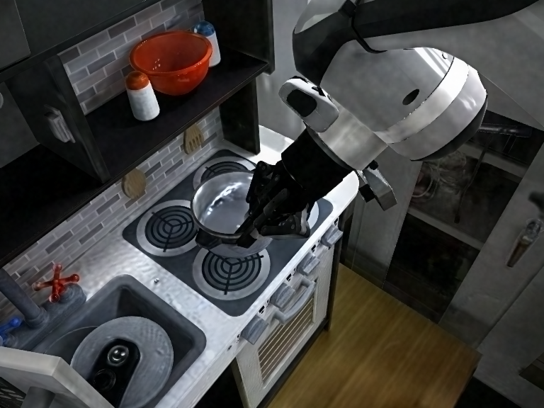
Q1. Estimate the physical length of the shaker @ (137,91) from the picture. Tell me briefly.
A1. Judging from the image, the shaker @ (137,91) is about 63 mm long.

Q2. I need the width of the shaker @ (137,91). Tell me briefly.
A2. Side to side, the width of the shaker @ (137,91) is about 32 mm.

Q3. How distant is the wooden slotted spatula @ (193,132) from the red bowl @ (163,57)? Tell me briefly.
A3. The distance from the red bowl @ (163,57) to the wooden slotted spatula @ (193,132) is 163 mm.

